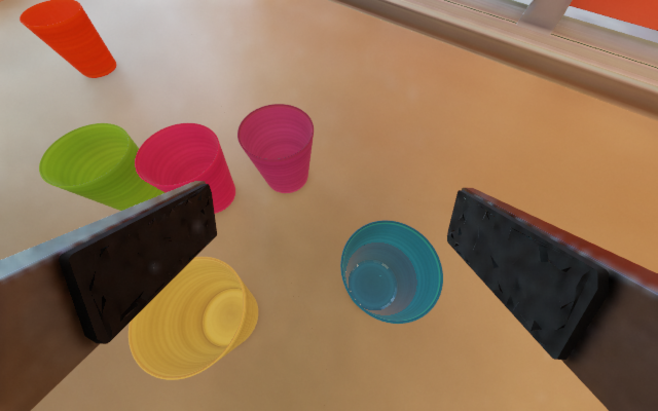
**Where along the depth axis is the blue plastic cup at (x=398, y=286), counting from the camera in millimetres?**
205 mm.

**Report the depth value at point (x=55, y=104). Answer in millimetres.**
365 mm.

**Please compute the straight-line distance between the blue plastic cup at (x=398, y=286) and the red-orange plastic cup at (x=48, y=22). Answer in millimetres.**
611 mm.

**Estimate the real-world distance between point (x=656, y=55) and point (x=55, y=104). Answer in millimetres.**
930 mm.

